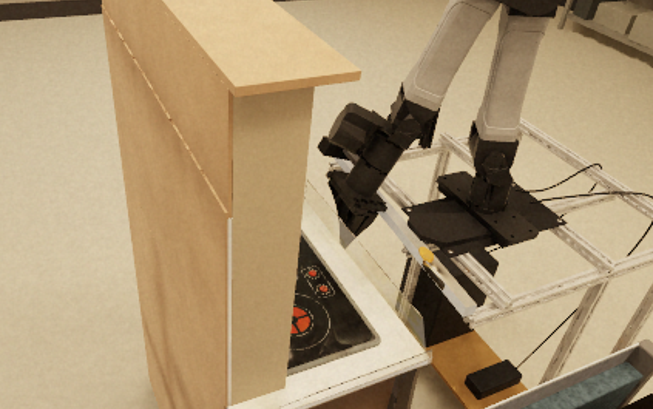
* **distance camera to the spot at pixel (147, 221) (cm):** 97.6
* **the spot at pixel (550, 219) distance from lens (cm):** 105.2
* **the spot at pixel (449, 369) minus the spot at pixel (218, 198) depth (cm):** 99.5
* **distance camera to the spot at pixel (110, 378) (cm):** 150.3
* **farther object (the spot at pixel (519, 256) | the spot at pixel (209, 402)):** spot at pixel (519, 256)
